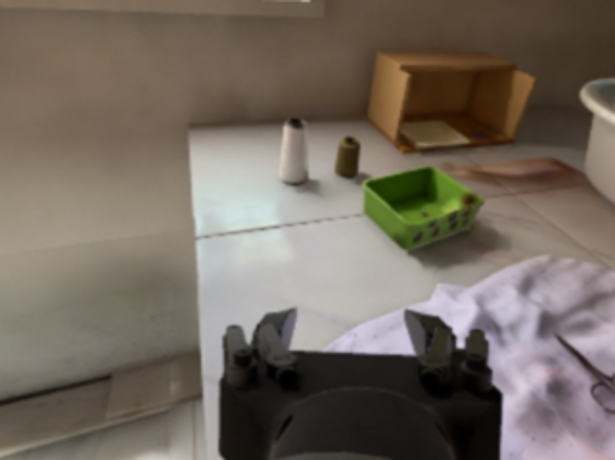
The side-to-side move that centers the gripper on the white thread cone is 8.9 centimeters left.
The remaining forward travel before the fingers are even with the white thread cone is 36.2 centimeters.
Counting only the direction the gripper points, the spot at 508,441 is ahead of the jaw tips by 5.7 centimeters.
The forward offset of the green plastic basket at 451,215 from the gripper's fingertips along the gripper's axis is 28.0 centimeters.
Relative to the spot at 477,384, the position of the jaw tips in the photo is higher.
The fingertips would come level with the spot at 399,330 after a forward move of 15.3 centimeters.
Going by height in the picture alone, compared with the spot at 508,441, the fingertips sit higher.
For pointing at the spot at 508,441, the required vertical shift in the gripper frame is down.
